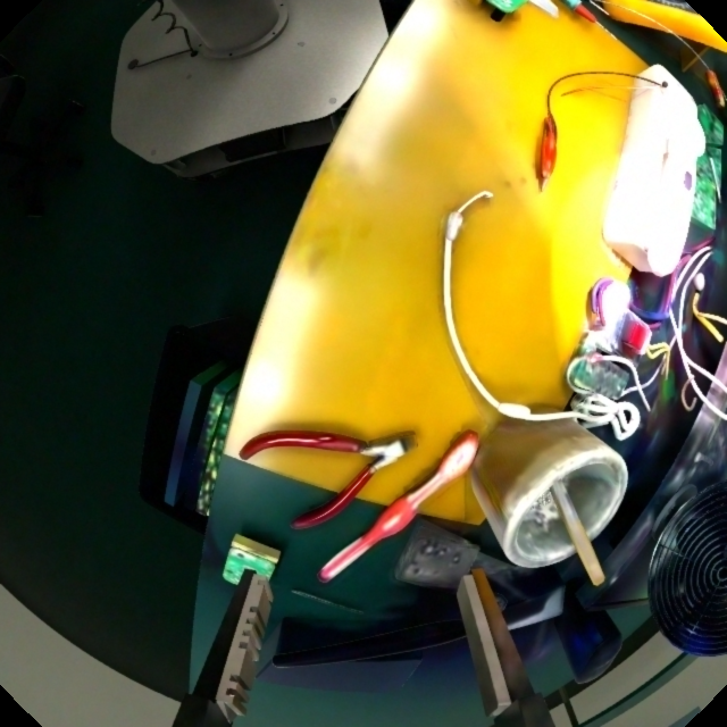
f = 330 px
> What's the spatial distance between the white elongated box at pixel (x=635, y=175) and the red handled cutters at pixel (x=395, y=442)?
10.3 inches
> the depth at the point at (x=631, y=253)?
7.0 inches
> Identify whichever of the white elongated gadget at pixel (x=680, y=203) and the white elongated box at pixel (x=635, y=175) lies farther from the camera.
the white elongated box
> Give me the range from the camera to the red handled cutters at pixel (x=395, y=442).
8.8 inches
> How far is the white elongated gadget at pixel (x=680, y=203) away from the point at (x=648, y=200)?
1.0 inches
